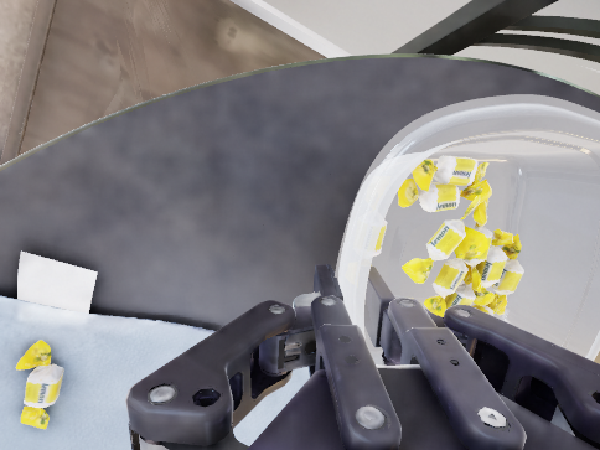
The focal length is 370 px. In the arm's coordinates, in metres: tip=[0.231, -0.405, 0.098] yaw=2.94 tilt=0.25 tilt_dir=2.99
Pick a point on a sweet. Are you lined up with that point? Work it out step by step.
Sweet: pixel (450, 201)
Going straight down, the gripper lands at: (299, 238)
Offset right in the picture ≈ 0.068 m
Offset up in the picture ≈ 0.035 m
Picture right, in the arm's axes = (cos(yaw), sin(yaw)) = (cos(2.94), sin(2.94)) = (-0.980, 0.200)
Picture up, in the arm's axes = (-sin(yaw), cos(yaw)) = (-0.200, -0.980)
Move = offset right × picture right + offset up × picture up = 0.068 × (-0.980, 0.200) + 0.035 × (-0.200, -0.980) = (-0.074, -0.021) m
New position = tip + move = (0.231, -0.405) + (-0.074, -0.021) = (0.157, -0.426) m
Length of the move = √((-0.074)² + (-0.021)²) = 0.077 m
Lined up (within 0.02 m)? 0.077 ≥ 0.02, so no
